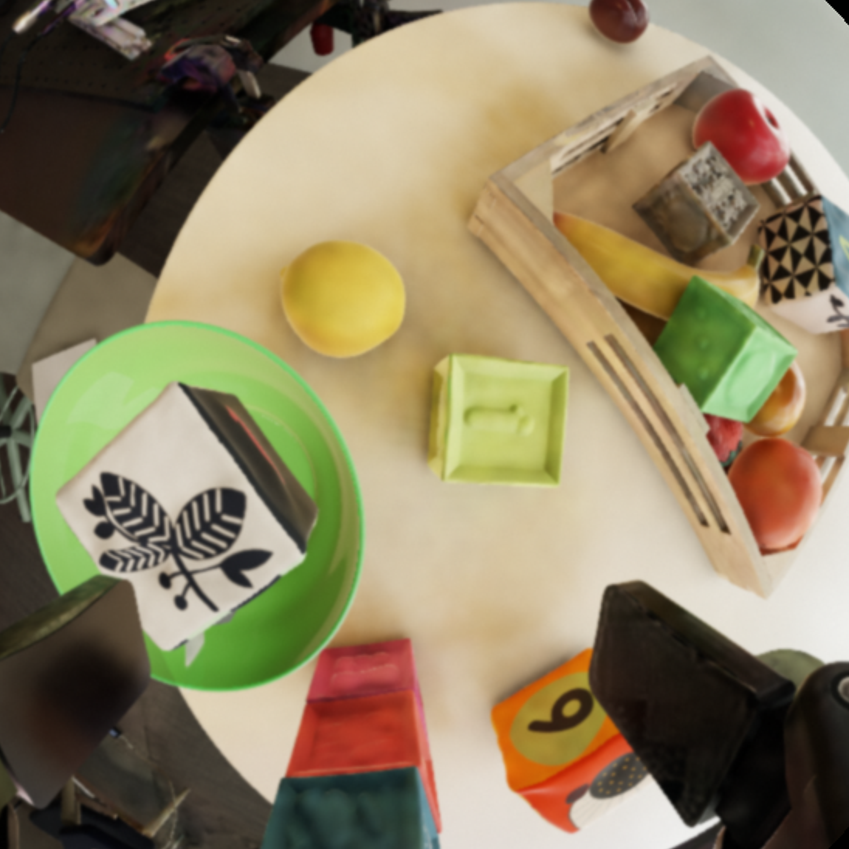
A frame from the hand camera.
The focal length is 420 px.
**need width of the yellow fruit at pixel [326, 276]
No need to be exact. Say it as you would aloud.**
Six centimetres

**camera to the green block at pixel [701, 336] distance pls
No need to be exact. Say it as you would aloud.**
Seventeen centimetres

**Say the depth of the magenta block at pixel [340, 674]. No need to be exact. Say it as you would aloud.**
Twenty centimetres

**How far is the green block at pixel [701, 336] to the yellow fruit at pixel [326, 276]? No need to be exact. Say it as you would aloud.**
Nineteen centimetres

